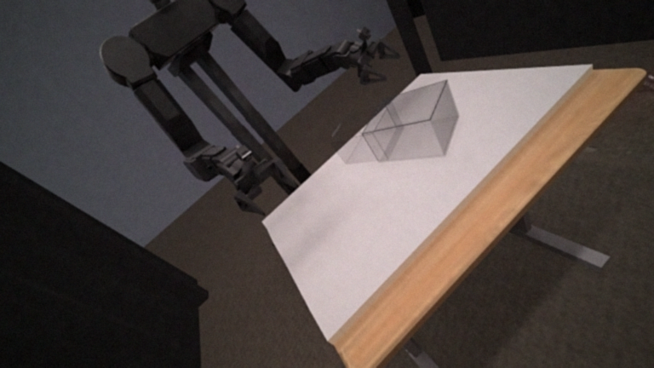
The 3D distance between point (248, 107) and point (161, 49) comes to 38 centimetres.
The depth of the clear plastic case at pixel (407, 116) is 62 centimetres.
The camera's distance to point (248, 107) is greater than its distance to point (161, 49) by 32 centimetres.
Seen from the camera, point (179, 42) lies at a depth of 85 centimetres.
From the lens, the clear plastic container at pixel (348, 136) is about 86 centimetres away.
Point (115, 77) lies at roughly 79 centimetres from the camera.
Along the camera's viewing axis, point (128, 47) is 77 centimetres out.
